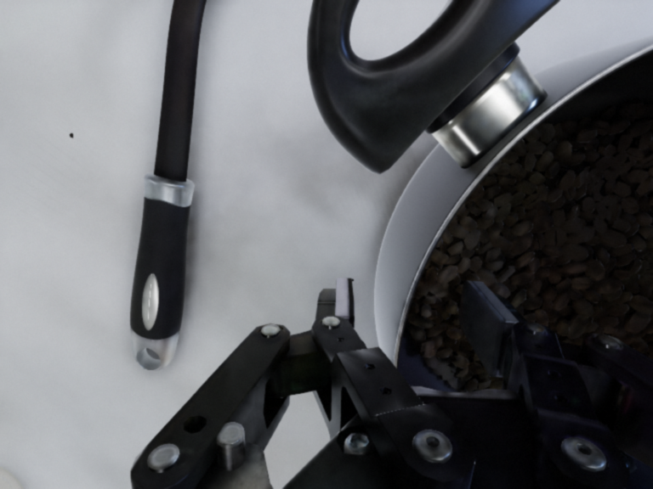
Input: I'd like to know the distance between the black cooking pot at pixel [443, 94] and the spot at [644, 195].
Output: 18.2cm
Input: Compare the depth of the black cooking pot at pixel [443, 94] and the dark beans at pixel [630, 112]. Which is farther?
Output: the dark beans
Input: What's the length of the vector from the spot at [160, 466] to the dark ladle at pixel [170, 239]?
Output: 15.2cm
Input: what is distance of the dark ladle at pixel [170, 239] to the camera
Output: 20.6cm
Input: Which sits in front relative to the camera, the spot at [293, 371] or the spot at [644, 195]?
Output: the spot at [293, 371]
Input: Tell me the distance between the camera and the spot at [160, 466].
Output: 7.0cm
